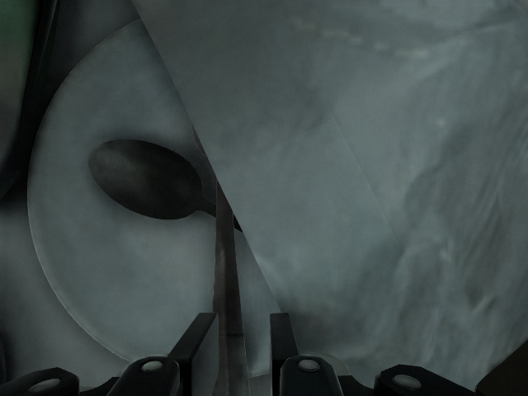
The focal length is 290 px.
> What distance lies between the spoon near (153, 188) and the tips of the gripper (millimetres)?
~82 millimetres
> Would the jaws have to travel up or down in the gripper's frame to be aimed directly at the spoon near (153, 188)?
Up
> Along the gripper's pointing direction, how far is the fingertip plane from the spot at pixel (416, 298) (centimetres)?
~0.9 centimetres
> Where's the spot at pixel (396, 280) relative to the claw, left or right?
Right
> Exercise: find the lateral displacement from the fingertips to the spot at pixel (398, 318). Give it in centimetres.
Right: 6.0 centimetres
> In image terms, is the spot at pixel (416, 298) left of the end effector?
No
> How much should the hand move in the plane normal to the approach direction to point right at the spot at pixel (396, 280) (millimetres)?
Right: 58 millimetres / up: 20 millimetres
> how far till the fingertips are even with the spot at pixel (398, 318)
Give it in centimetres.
~0.8 centimetres
